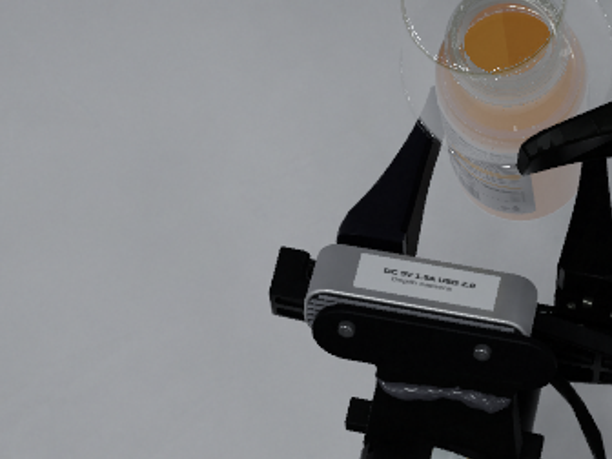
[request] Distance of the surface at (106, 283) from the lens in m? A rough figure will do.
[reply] 1.4 m.
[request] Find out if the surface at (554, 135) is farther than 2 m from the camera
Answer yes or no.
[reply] No.
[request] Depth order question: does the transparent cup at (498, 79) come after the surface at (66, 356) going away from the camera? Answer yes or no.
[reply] No.
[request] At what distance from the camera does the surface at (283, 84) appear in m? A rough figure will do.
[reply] 1.5 m.
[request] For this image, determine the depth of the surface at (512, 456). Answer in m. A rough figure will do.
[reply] 1.1 m.
